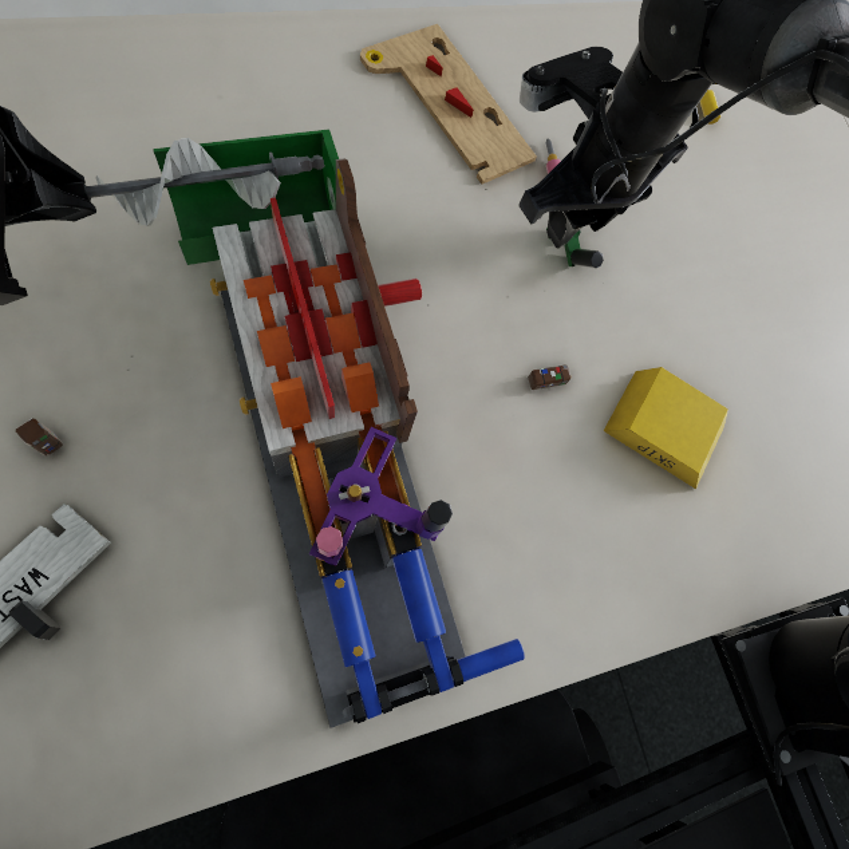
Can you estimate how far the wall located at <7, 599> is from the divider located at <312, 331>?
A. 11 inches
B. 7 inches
A. 11 inches
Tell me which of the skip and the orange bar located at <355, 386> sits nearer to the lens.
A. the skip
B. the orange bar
B. the orange bar
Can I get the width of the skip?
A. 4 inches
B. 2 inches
A. 4 inches
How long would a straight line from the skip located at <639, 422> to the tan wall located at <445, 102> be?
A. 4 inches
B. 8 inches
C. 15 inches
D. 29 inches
C. 15 inches
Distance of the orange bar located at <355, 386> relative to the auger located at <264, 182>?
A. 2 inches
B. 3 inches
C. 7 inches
C. 7 inches
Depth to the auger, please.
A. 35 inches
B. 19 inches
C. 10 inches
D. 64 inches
B. 19 inches
